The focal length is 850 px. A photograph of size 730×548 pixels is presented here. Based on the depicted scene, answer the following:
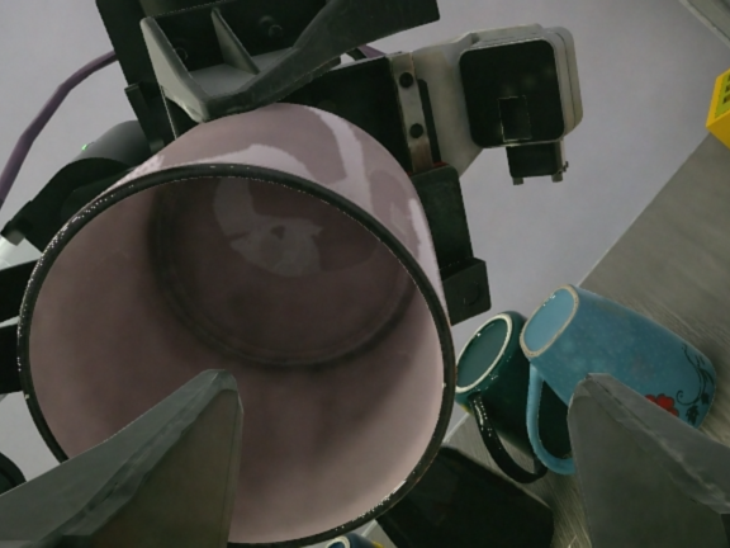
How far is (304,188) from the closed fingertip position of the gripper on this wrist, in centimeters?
4.1

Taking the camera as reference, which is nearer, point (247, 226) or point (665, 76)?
point (247, 226)

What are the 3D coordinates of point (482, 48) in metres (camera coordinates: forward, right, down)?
(0.333, 0.046, -0.088)

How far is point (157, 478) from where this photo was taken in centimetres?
10.1

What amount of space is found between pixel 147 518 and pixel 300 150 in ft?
0.324

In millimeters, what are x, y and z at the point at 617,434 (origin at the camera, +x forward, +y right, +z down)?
(115, 35, 22)

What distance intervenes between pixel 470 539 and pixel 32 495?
1.609 feet

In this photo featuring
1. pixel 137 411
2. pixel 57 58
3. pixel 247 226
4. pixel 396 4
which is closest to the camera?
pixel 137 411

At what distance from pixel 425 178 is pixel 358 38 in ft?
0.232

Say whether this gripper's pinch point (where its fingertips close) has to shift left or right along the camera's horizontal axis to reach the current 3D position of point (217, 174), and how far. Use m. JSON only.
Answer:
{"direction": "left", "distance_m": 0.035}

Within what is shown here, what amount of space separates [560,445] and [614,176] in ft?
1.045

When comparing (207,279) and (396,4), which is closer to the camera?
(207,279)

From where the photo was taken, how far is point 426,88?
335 mm

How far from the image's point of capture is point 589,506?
13.4 centimetres

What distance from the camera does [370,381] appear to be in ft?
0.788

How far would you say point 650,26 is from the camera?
0.774 metres

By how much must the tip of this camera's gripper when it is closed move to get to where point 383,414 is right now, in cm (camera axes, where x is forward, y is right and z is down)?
(7.6, -0.2, 2.0)

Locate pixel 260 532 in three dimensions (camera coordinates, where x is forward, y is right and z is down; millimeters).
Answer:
(194, -24, 58)

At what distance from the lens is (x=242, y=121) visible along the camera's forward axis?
0.205m

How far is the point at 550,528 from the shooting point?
0.570 m

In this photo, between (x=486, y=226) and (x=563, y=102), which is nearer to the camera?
(x=563, y=102)

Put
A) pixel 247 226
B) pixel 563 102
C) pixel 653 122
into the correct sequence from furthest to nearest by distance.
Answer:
pixel 653 122, pixel 563 102, pixel 247 226

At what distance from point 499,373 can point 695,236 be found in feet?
0.630

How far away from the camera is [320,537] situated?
18.9 centimetres

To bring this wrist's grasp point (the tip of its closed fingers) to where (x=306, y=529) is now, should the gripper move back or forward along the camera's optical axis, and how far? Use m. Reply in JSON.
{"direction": "forward", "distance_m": 0.049}

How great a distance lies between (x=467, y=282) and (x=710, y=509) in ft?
0.821

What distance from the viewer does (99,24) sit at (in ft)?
2.452
